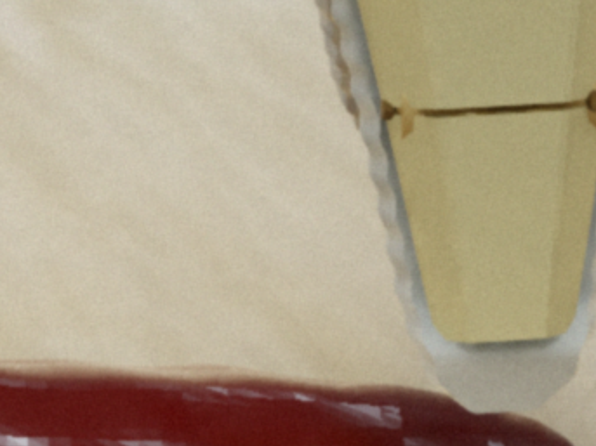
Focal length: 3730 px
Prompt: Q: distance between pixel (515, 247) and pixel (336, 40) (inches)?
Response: 3.1 inches

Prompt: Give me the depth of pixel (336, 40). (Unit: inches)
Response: 24.7 inches

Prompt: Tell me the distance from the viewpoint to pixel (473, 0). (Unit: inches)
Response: 21.7 inches

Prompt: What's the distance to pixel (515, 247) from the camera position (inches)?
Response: 22.1 inches

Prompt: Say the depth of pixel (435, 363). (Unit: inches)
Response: 22.4 inches

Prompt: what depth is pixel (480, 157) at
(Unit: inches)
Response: 22.0 inches

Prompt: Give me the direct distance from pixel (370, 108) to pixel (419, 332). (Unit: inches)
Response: 1.4 inches

